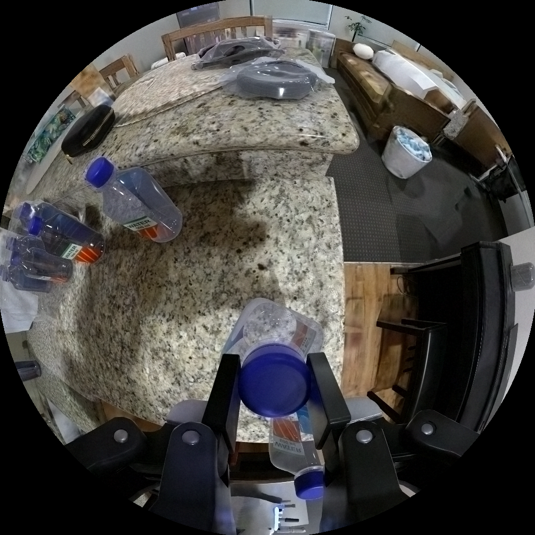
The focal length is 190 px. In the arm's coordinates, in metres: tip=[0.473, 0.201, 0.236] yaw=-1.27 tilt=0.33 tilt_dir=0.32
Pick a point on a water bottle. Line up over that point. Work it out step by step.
Water bottle: pixel (164, 223)
Where the gripper would land: (270, 323)
Gap right in the picture ≈ -0.147 m
Gap up in the picture ≈ 0.130 m
Picture right, in the arm's axes = (cos(yaw), sin(yaw)) = (cos(-1.27), sin(-1.27)) = (0.296, -0.955)
Picture up, in the arm's axes = (-sin(yaw), cos(yaw)) = (0.955, 0.296)
Move = gap right × picture right + gap up × picture up = -0.147 × (0.296, -0.955) + 0.130 × (0.955, 0.296) = (0.081, 0.179) m
New position = tip + move = (0.473, 0.201) + (0.081, 0.179) = (0.554, 0.380) m
Distance to move = √(0.081² + 0.179²) = 0.196 m
Lined up before the move (within 0.02 m)? 0.196 ≥ 0.02, so no
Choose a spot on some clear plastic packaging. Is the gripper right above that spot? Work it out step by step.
Clear plastic packaging: pixel (246, 73)
Where the gripper would land: (270, 323)
Gap right in the picture ≈ -0.033 m
Gap up in the picture ≈ 0.356 m
Picture right, in the arm's axes = (cos(yaw), sin(yaw)) = (cos(-1.27), sin(-1.27)) = (0.296, -0.955)
Picture up, in the arm's axes = (-sin(yaw), cos(yaw)) = (0.955, 0.296)
Move = gap right × picture right + gap up × picture up = -0.033 × (0.296, -0.955) + 0.356 × (0.955, 0.296) = (0.330, 0.137) m
New position = tip + move = (0.473, 0.201) + (0.330, 0.137) = (0.803, 0.338) m
Distance to move = √(0.330² + 0.137²) = 0.357 m
Lined up (within 0.02 m)? 0.357 ≥ 0.02, so no
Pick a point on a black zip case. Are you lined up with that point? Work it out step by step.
Black zip case: pixel (101, 136)
Where the gripper would land: (270, 323)
Gap right in the picture ≈ -0.314 m
Gap up in the picture ≈ 0.308 m
Picture right, in the arm's axes = (cos(yaw), sin(yaw)) = (cos(-1.27), sin(-1.27)) = (0.296, -0.955)
Picture up, in the arm's axes = (-sin(yaw), cos(yaw)) = (0.955, 0.296)
Move = gap right × picture right + gap up × picture up = -0.314 × (0.296, -0.955) + 0.308 × (0.955, 0.296) = (0.201, 0.391) m
New position = tip + move = (0.473, 0.201) + (0.201, 0.391) = (0.674, 0.592) m
Distance to move = √(0.201² + 0.391²) = 0.440 m
Lined up (within 0.02 m)? 0.440 ≥ 0.02, so no
